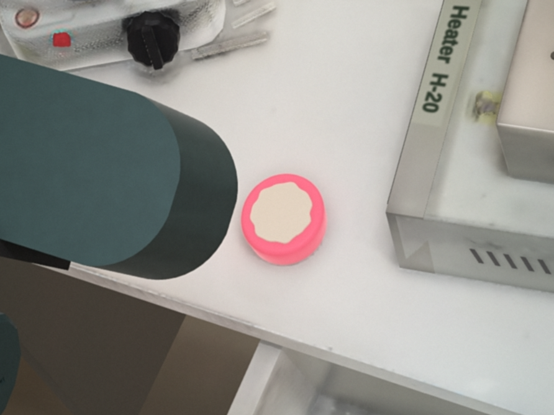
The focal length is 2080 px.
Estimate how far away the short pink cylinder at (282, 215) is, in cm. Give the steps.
Real span ≈ 5.0 cm
Endpoints: (270, 177), (298, 261)
Span in the image = √((298 − 270)² + (261 − 177)²) = 89 px
Distance = focal length × real span / span in the image = 2080 × 5.0 / 89 = 116.9 cm
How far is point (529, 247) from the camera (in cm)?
105.4
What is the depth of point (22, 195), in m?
0.491
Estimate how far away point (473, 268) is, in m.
1.102
